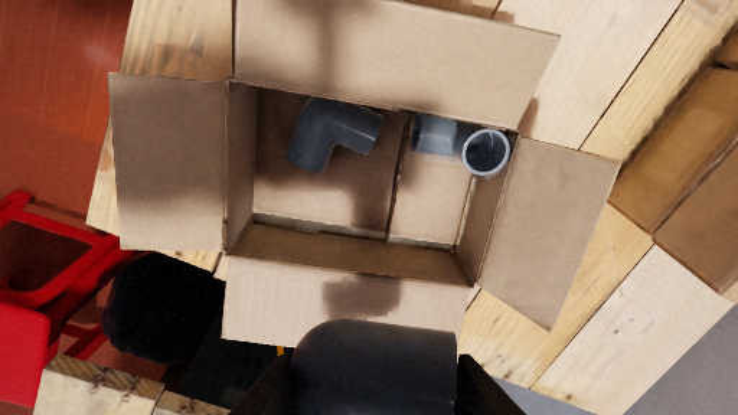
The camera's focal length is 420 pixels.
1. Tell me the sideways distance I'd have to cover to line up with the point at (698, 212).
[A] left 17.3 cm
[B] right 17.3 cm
[B] right 17.3 cm
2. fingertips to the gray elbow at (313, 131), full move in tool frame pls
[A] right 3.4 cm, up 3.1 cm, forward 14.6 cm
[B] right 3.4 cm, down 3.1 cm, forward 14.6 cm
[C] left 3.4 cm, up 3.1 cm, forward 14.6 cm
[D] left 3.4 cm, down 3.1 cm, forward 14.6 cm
[C] left 3.4 cm, up 3.1 cm, forward 14.6 cm
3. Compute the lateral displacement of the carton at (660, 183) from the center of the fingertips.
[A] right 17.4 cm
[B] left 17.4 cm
[A] right 17.4 cm
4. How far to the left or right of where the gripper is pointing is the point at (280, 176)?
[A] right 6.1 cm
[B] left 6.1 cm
[B] left 6.1 cm
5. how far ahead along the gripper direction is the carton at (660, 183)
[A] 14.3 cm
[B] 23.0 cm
[A] 14.3 cm
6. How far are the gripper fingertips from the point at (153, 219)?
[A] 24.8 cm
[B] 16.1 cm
[B] 16.1 cm
